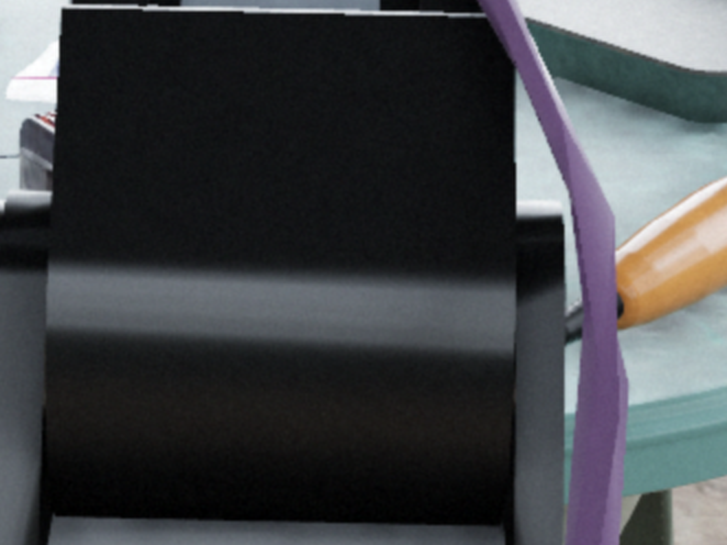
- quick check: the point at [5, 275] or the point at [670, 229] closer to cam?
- the point at [5, 275]
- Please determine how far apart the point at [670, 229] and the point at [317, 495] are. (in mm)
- 356 millimetres
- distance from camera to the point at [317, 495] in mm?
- 516 millimetres
